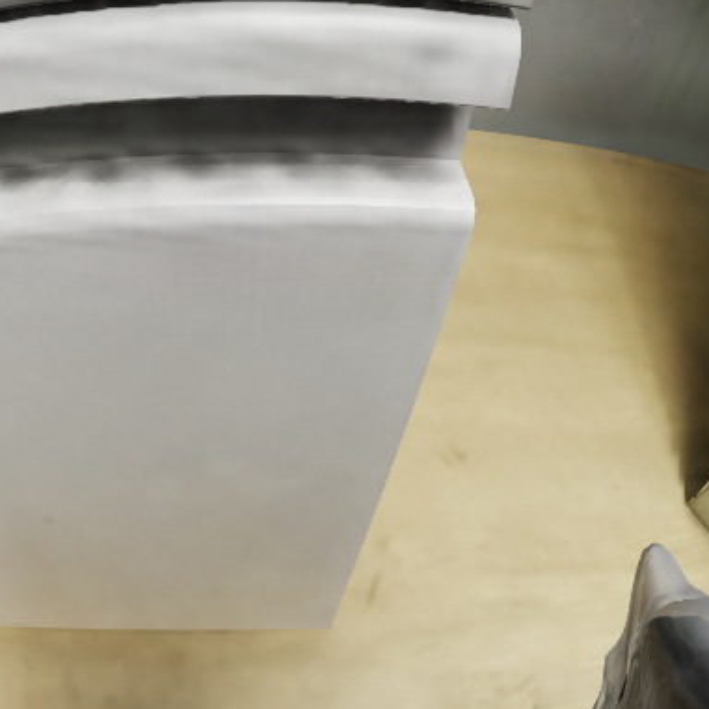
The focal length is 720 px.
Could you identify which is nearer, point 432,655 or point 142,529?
point 142,529

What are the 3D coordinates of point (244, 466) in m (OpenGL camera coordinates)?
(-0.029, -0.030, -0.188)

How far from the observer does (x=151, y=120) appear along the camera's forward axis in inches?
4.55

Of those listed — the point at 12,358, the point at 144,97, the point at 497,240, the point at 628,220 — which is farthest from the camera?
the point at 628,220

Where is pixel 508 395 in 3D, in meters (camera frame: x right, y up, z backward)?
(0.107, -0.026, -0.488)

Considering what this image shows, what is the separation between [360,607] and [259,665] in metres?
0.066

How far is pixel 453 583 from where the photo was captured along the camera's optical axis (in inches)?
15.85

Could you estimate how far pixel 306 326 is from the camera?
0.465 feet

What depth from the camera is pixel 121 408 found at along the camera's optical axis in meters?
0.160

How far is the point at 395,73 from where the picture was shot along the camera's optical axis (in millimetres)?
98

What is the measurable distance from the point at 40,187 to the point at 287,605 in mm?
231

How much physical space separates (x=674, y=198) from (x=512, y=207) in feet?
0.623

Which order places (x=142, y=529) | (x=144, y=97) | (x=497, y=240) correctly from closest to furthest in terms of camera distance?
1. (x=144, y=97)
2. (x=142, y=529)
3. (x=497, y=240)

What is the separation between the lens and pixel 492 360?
1.656 feet

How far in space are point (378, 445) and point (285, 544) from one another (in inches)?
2.85

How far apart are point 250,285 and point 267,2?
5.4 cm

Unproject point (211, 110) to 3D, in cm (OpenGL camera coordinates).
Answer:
(-2.3, 4.2, -11.6)

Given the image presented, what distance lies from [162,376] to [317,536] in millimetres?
103

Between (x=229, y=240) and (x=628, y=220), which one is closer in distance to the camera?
(x=229, y=240)

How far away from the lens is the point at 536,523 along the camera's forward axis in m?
0.433

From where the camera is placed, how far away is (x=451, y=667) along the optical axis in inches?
14.66

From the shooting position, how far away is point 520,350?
0.513 meters
